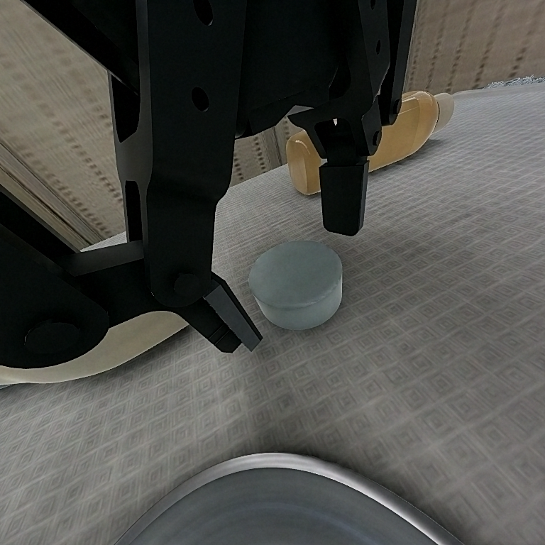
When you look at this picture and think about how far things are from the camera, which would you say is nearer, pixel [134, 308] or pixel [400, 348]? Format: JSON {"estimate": "pixel [134, 308]"}
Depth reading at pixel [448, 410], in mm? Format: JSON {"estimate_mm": 61}
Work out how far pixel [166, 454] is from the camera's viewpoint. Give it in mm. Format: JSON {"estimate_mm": 72}
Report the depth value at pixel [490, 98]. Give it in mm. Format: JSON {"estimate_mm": 291}
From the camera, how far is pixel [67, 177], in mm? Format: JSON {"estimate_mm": 312}
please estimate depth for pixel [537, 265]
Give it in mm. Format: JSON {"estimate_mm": 87}
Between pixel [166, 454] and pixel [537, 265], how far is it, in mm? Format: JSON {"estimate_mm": 190}
